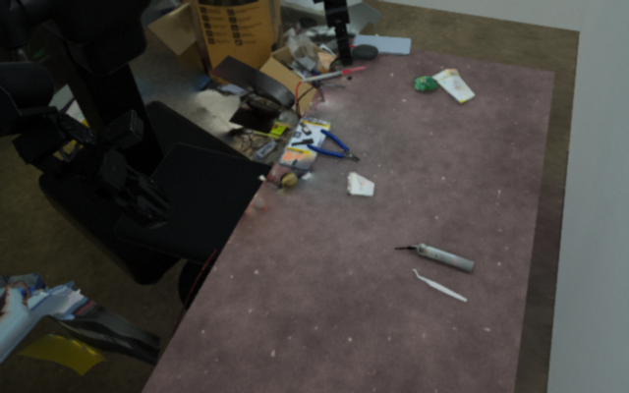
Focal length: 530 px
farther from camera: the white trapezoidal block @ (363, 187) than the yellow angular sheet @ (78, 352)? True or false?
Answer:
false
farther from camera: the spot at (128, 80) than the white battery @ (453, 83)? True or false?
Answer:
true
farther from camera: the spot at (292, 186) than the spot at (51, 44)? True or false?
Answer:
false
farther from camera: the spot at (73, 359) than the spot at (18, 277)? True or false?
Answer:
true
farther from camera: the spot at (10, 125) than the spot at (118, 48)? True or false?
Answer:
false
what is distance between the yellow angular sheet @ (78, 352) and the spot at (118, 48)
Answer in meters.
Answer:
0.78
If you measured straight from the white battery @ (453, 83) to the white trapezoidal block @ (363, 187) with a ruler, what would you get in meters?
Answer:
0.42
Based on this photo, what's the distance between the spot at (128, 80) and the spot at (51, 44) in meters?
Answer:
0.22
